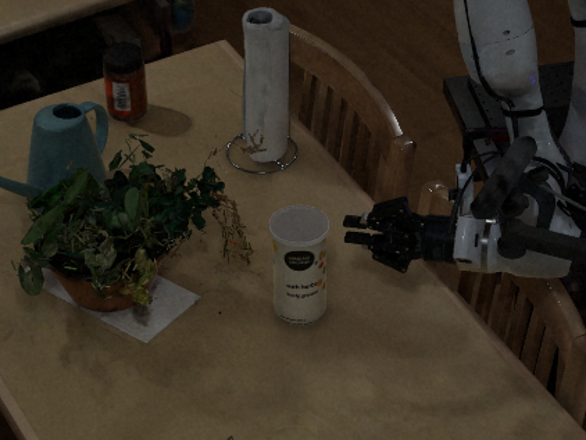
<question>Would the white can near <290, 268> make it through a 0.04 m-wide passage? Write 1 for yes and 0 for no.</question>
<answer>0</answer>
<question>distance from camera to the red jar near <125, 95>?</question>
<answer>Around 3.69 m</answer>
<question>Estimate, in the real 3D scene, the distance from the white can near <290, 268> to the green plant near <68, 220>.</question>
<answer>Around 0.38 m</answer>
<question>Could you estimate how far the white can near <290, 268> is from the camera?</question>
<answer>Around 3.21 m</answer>
